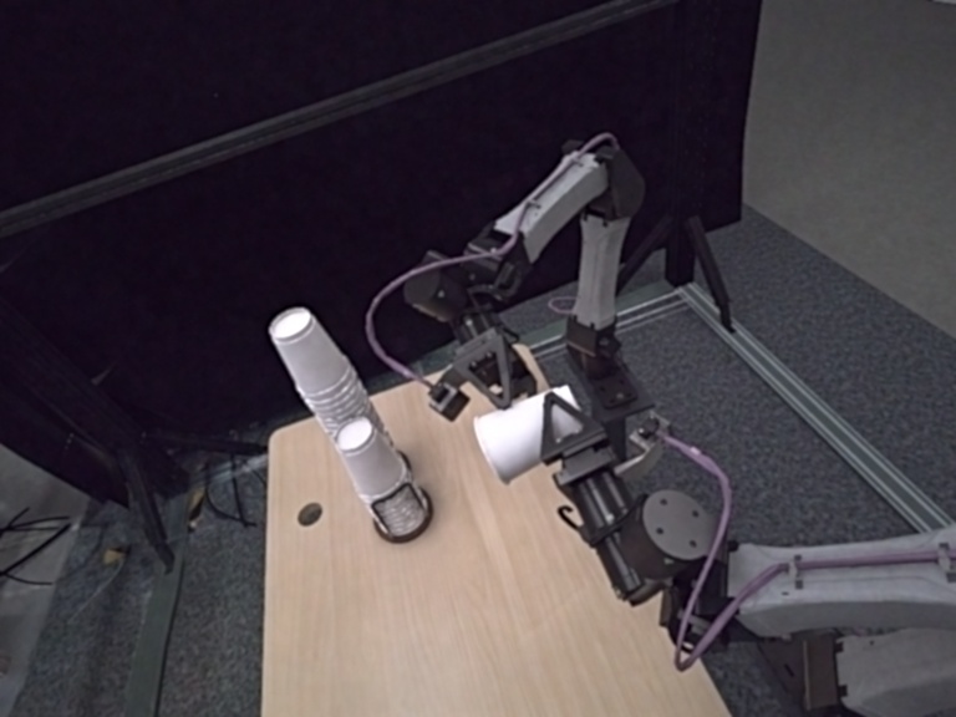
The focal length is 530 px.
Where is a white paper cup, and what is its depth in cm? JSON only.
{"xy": [369, 456], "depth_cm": 77.6}
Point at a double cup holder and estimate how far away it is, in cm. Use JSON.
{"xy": [430, 517], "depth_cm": 91.8}
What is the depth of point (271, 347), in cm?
221.6
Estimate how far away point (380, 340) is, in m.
2.256
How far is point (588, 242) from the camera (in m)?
0.862
